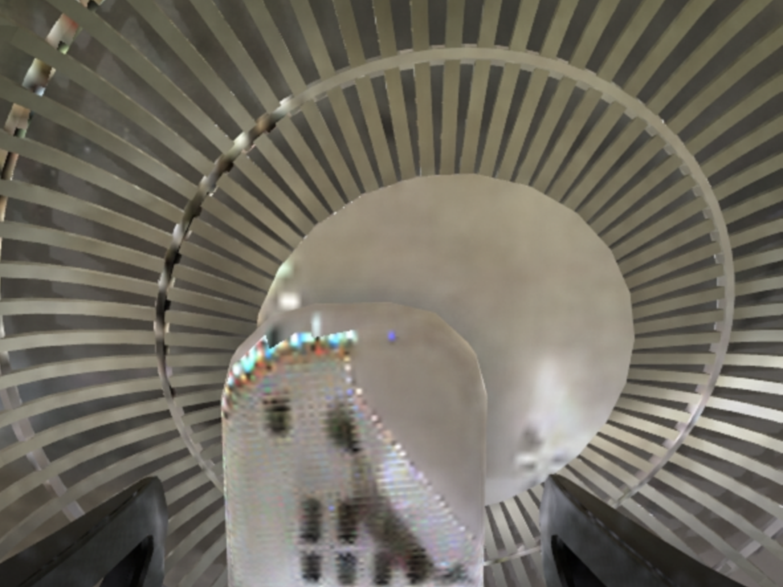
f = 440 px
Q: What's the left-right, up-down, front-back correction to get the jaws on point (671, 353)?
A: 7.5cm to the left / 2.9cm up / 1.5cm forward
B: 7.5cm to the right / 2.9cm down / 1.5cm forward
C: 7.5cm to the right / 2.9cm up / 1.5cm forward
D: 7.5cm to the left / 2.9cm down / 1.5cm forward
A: C: 7.5cm to the right / 2.9cm up / 1.5cm forward
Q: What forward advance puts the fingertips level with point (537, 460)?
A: 1.4cm
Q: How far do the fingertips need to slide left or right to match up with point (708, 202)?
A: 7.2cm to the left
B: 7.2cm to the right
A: B: 7.2cm to the right
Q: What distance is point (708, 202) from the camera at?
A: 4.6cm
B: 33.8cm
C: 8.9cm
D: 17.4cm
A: C: 8.9cm
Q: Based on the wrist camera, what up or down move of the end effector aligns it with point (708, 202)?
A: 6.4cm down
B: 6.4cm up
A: B: 6.4cm up
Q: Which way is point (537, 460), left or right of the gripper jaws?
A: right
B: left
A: A: right
